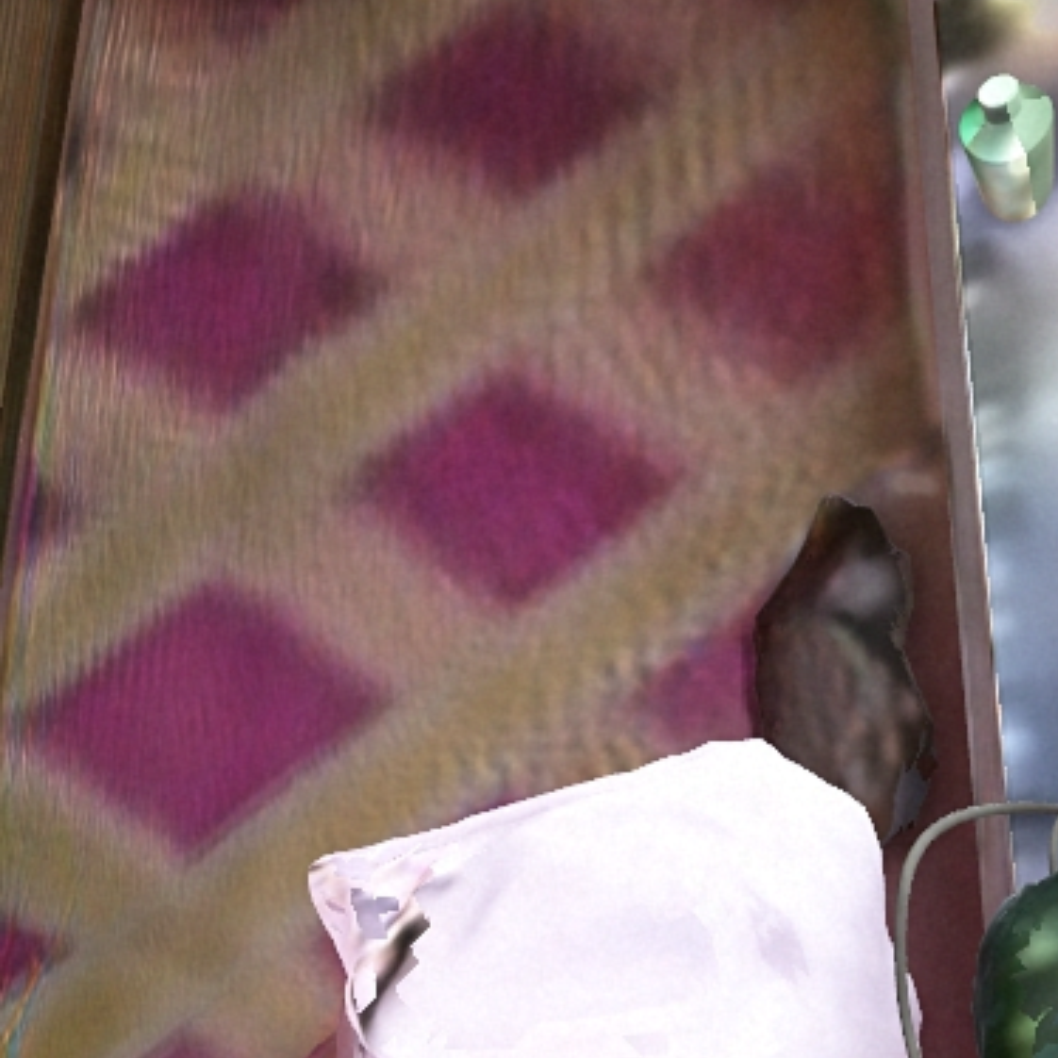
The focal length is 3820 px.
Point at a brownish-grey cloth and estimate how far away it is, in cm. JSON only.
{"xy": [881, 739], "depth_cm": 216.4}
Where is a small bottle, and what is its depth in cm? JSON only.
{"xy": [994, 145], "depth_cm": 207.0}
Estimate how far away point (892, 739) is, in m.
2.163
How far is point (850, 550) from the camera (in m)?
2.272
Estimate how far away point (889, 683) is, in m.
2.184
